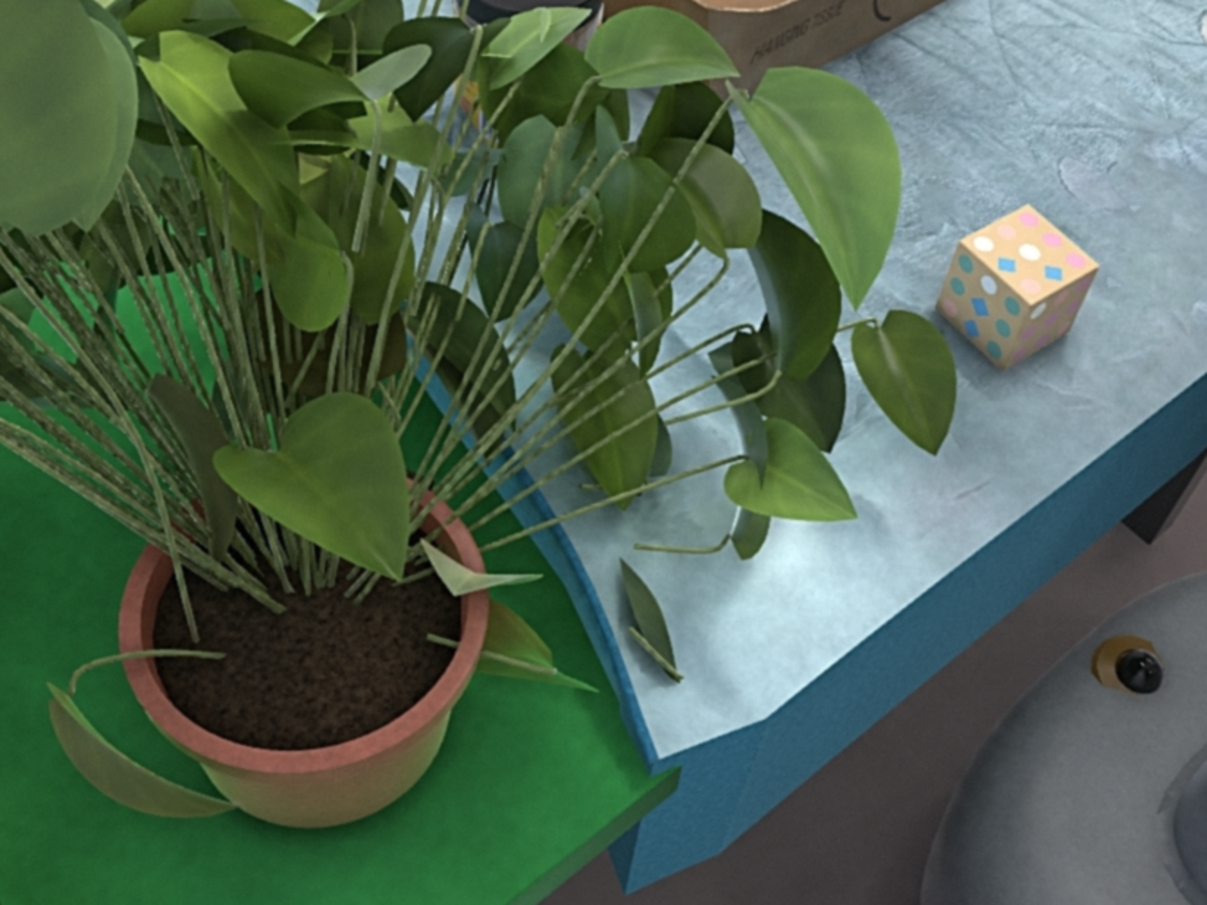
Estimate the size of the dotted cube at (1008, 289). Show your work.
Real size ≈ 7.7 cm
Opposite edges: (966, 336), (1062, 233)
Size in the image = √((1062 − 966)² + (336 − 233)²) = 141 px
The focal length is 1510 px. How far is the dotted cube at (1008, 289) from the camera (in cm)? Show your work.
Distance from the camera = focal length × real size / size in the image = 1510 × 7.7 / 141 = 82.5 cm
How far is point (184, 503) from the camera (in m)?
0.58
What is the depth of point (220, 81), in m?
0.54
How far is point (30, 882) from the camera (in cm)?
60.1
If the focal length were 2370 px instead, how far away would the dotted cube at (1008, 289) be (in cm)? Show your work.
Distance from the camera = focal length × real size / size in the image = 2370 × 7.7 / 141 = 129.4 cm
